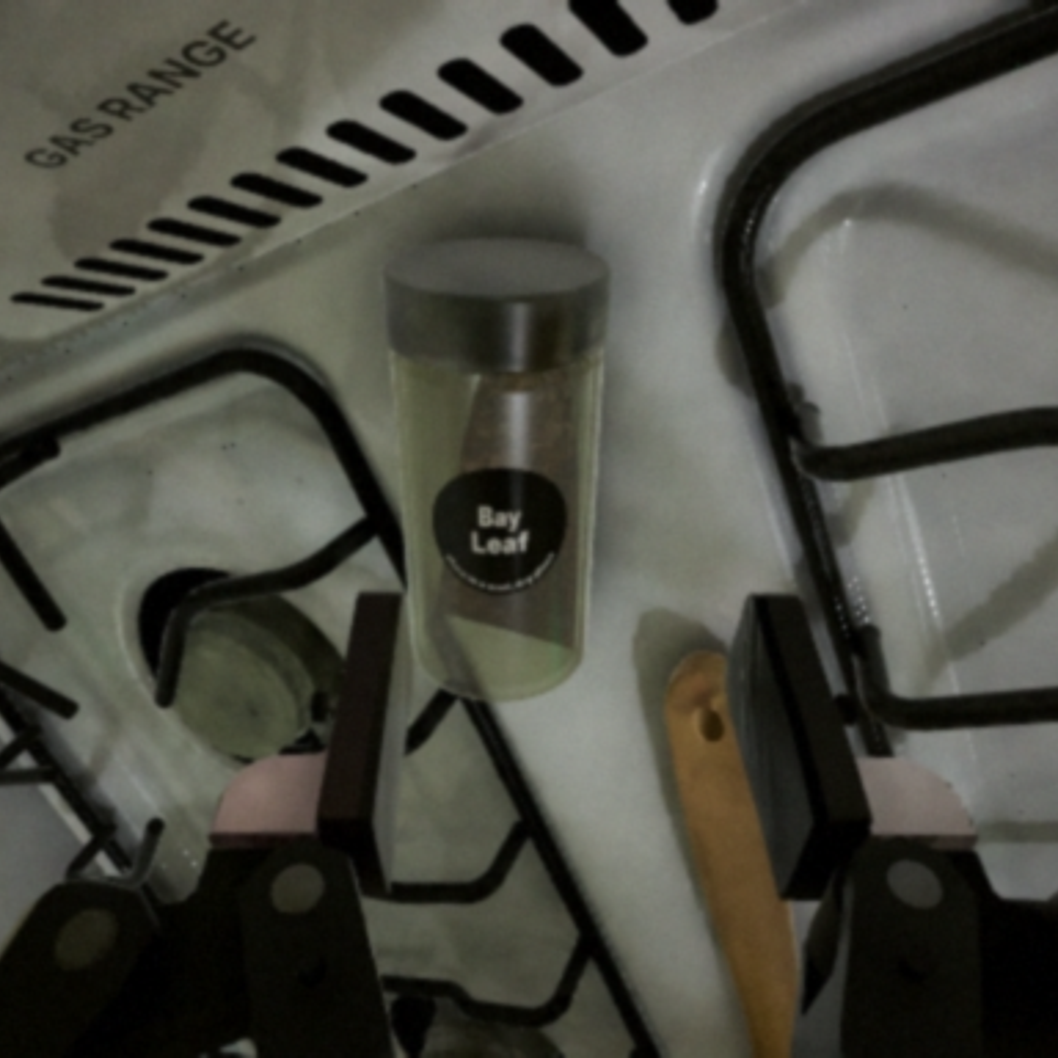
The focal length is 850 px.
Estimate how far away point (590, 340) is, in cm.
15.4
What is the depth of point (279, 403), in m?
0.254
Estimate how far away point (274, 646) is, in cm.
30.0
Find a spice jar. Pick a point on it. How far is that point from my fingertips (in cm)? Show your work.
Where the fingertips would meet: pixel (573, 613), depth ≈ 13.0 cm
Spice jar: pixel (494, 516), depth ≈ 16.4 cm
Forward = object depth - fingertip depth = 16.4 - 13.0 = 3.4 cm
Right of the fingertips ≈ -1.3 cm
Down from the fingertips ≈ -1.5 cm
Distance = sqrt(forward^2 + right^2 + down^2) = sqrt(3.4^2 + (-1.3)^2 + (-1.5)^2) = 3.9 cm
